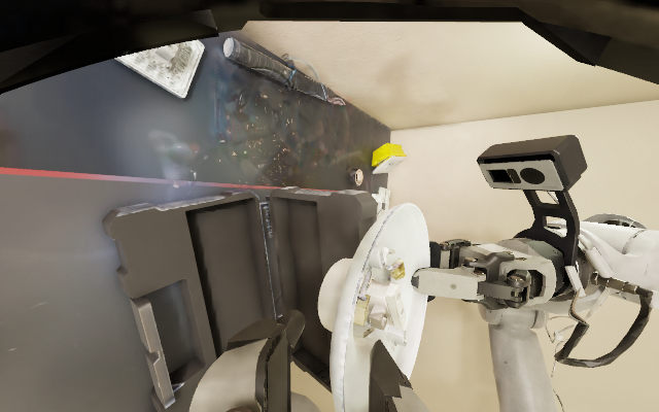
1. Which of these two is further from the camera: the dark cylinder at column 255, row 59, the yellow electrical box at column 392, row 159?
The yellow electrical box, by depth.
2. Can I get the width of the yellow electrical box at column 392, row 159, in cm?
That'd be about 10.5 cm.
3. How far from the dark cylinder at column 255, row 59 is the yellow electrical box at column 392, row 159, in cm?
45.9 cm
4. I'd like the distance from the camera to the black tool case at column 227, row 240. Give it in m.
I'd estimate 0.352 m.
